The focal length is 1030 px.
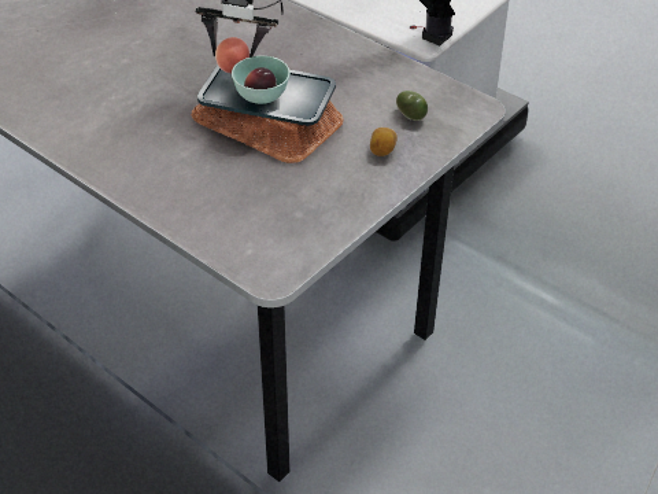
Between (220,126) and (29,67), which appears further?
(29,67)

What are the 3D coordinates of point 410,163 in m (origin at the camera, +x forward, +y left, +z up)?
(2.124, -0.168, 0.171)

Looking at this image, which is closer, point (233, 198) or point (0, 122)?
point (233, 198)

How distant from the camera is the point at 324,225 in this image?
78.42 inches

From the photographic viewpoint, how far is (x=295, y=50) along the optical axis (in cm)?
241.3

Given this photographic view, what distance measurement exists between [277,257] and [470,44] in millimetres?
1206

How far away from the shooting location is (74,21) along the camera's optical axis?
2494mm

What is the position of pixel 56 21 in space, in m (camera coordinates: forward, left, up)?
(2.493, 0.662, 0.549)

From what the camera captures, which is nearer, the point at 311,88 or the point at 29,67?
the point at 311,88

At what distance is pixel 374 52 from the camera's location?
2407 mm

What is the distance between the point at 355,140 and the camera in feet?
7.142

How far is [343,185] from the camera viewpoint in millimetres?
2074

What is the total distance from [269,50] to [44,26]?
21.87 inches

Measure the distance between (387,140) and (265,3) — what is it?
0.655m

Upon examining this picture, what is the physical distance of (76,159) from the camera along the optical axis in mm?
2126

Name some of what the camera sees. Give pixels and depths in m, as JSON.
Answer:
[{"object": "brown wicker basket", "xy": [226, 125], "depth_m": 2.179}, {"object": "teal green bowl", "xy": [284, 69], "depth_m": 2.155}, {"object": "green fruit", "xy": [416, 103], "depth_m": 2.186}]

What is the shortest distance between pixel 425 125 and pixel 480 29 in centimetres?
77.3

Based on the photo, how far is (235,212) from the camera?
201.7 centimetres
